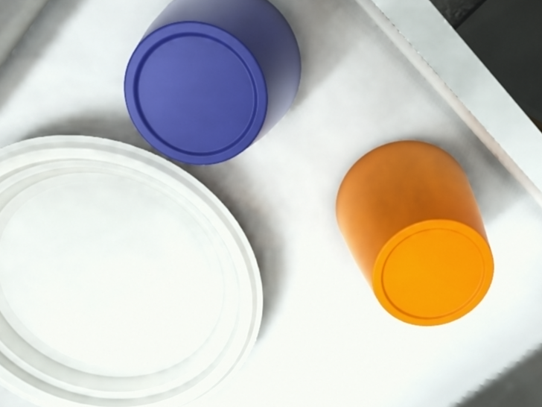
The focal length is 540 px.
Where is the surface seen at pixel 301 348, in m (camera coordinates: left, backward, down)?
(-0.020, -0.336, 0.091)

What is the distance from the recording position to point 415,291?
0.748ft

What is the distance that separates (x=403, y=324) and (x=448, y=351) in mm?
36

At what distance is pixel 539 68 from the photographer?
1.619ft

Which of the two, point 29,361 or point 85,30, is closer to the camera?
point 85,30

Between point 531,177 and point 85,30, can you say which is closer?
point 531,177

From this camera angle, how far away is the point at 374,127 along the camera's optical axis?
28.1 centimetres

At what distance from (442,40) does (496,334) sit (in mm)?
218

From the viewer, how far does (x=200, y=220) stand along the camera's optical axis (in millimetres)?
281

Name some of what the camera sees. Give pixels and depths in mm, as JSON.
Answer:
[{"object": "orange cup", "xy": [431, 212], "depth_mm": 219}, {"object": "blue cup", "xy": [228, 57], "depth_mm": 197}, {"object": "white plate", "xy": [107, 244], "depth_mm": 300}]

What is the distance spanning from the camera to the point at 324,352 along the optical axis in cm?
33.6

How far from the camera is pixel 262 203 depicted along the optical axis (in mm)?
301

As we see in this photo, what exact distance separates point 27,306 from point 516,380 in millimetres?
303

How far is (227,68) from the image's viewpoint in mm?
198

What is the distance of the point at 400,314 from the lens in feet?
0.76

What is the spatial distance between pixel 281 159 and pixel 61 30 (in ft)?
0.40

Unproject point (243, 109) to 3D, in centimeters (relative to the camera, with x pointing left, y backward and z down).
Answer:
(1.0, -20.3, -3.5)

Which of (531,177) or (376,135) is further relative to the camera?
(376,135)
